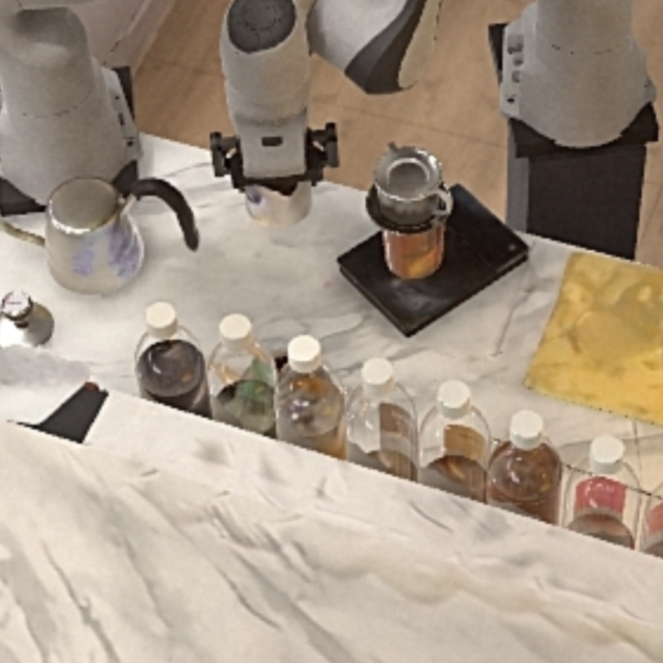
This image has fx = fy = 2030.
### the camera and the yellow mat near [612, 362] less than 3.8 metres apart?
yes

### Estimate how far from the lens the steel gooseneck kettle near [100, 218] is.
2.27 metres

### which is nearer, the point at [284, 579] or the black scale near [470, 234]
the point at [284, 579]

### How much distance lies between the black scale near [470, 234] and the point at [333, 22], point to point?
0.41 metres

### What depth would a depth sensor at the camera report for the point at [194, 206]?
2.41 metres

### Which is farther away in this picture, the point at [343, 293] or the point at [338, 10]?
the point at [343, 293]

